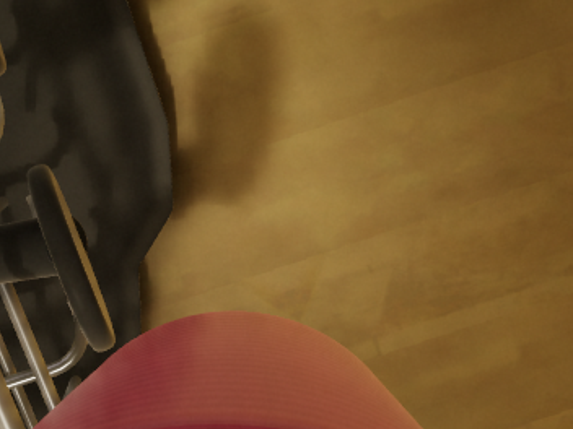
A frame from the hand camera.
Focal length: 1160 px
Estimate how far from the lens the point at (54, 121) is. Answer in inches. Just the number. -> 13.4
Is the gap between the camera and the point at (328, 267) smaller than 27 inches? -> Yes
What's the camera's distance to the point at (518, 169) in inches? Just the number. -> 14.3
